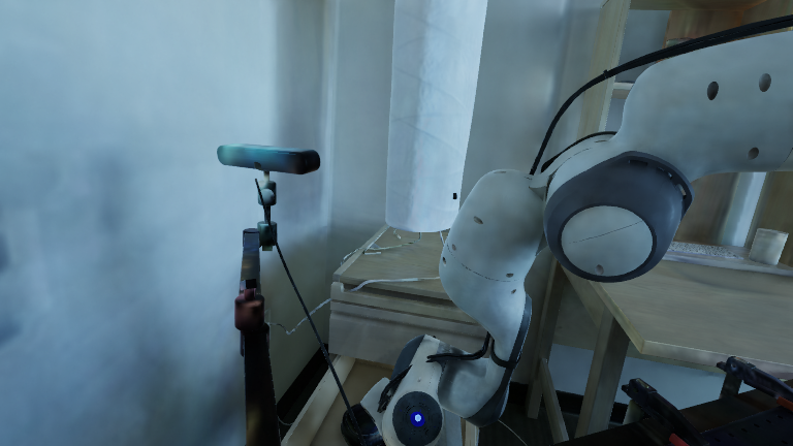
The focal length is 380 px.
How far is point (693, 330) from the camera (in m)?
0.697
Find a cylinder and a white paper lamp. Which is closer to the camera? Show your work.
Cylinder: at (763, 250), depth ~ 109.7 cm
White paper lamp: at (451, 41), depth ~ 89.7 cm
Comparison: 89.7 < 109.7
Closer: white paper lamp
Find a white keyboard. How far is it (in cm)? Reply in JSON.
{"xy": [709, 251], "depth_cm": 116.5}
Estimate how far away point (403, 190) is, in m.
0.976
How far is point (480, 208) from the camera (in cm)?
42.7
